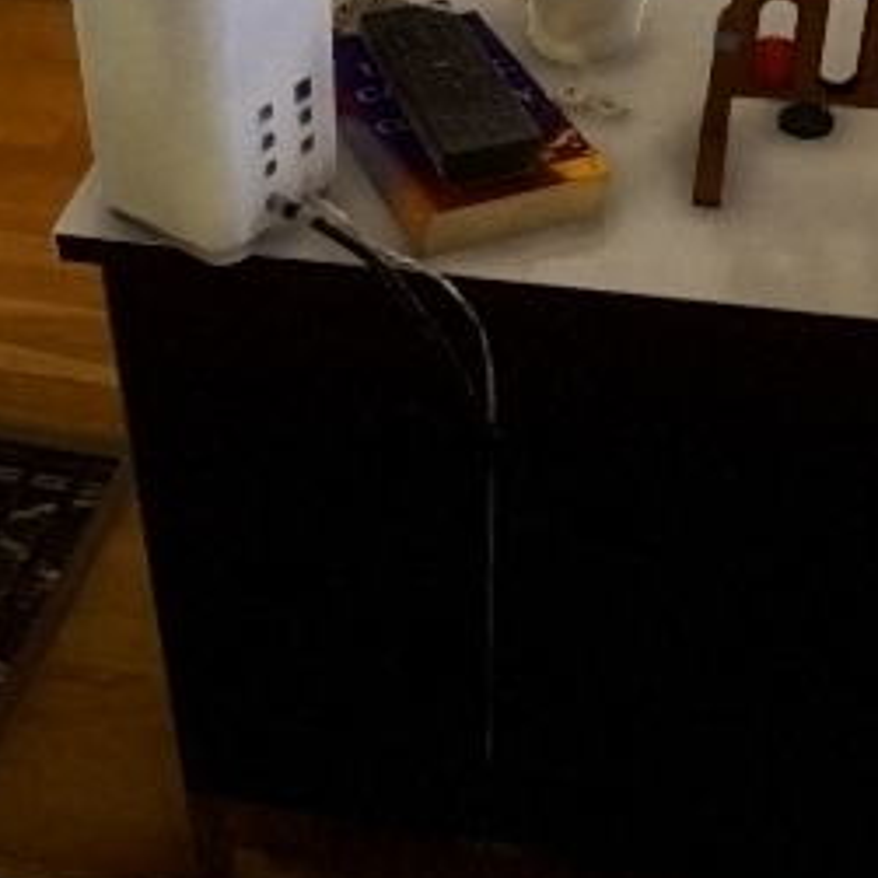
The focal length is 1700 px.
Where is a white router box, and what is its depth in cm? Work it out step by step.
Location: (211, 96)
Edge pixels: (81, 49), (332, 38)
Apparent size = sqrt((332 - 81)^2 + (49 - 38)^2) = 251 px
Physical size: about 12.7 cm
Depth = focal length * physical size / apparent size = 1700 * 12.7 / 251 = 86.0 cm
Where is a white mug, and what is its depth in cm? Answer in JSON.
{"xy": [564, 1], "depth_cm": 101.6}
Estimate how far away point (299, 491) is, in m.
1.010
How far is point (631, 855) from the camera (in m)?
1.158
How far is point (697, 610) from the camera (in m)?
1.004
